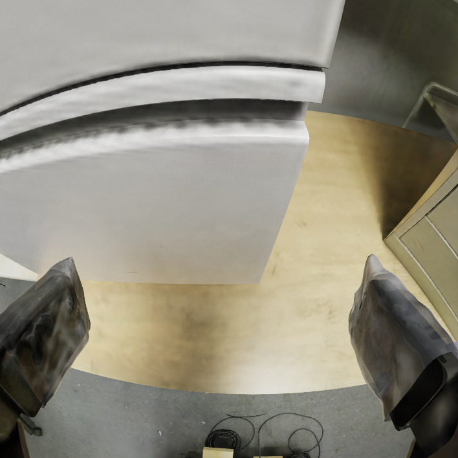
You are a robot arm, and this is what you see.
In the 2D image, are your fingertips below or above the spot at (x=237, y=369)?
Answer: above
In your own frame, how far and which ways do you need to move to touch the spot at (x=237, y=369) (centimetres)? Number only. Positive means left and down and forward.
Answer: [-1.4, +26.7, +16.8]
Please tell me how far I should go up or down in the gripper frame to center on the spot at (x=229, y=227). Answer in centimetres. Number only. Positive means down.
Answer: +2.0
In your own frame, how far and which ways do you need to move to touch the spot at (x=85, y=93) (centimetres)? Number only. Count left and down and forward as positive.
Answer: [+5.8, -7.1, +2.4]
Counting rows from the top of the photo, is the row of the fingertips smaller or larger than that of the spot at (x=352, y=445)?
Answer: smaller
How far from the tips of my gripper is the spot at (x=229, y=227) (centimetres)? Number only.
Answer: 10.9
